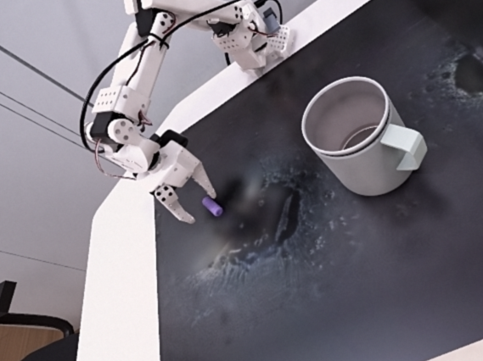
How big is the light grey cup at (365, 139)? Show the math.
Physical size ≈ 12.8 cm
Edges: (323, 89), (402, 183)
Apparent size = √((402 − 323)² + (183 − 89)²) = 123 px
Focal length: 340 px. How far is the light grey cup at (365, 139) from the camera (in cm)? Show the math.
Distance from the camera = focal length × physical size ÷ apparent size = 340 × 12.8 ÷ 123 = 35.4 cm
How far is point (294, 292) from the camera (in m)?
0.37
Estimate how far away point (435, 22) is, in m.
0.44
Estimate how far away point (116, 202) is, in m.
0.62
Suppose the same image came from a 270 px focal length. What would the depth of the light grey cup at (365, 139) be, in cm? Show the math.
Distance from the camera = focal length × physical size ÷ apparent size = 270 × 12.8 ÷ 123 = 28.1 cm
